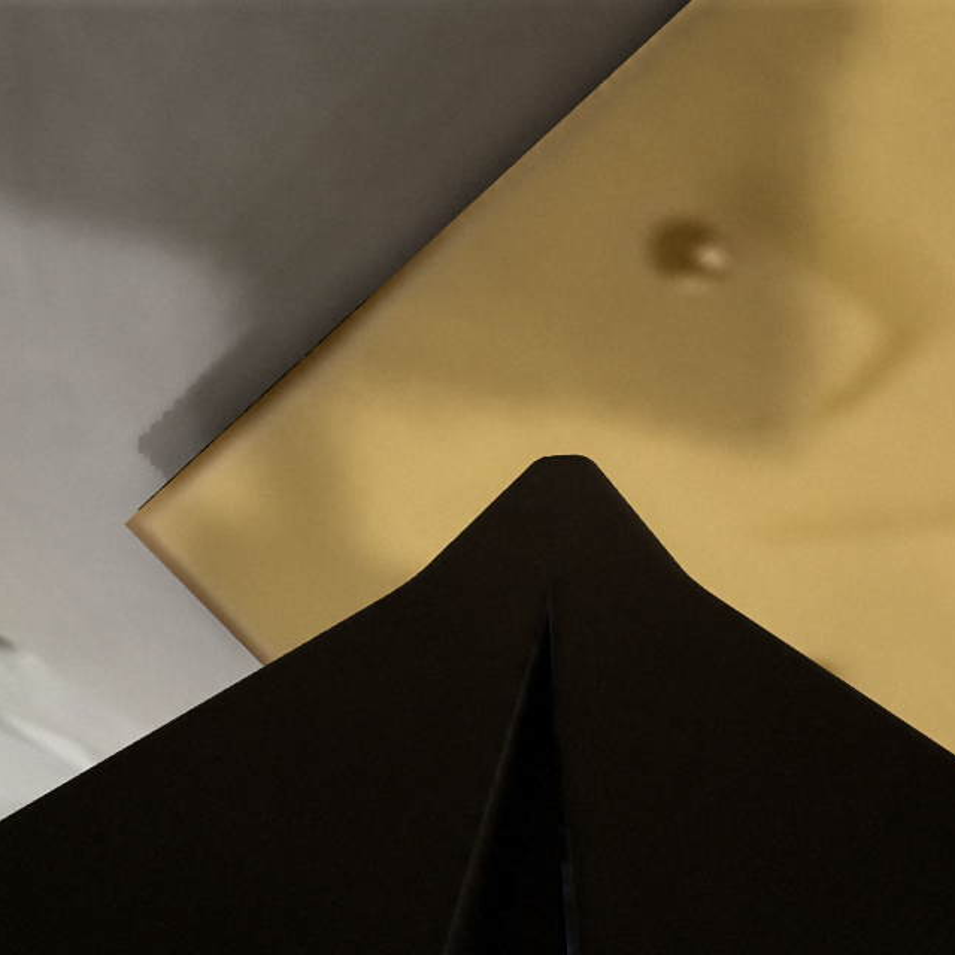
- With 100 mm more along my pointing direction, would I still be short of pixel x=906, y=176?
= No
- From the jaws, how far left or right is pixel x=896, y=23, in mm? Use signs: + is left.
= -30
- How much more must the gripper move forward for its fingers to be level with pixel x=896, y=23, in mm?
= 43
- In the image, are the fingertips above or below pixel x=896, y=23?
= Below
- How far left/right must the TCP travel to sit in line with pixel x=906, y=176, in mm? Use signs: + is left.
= -33
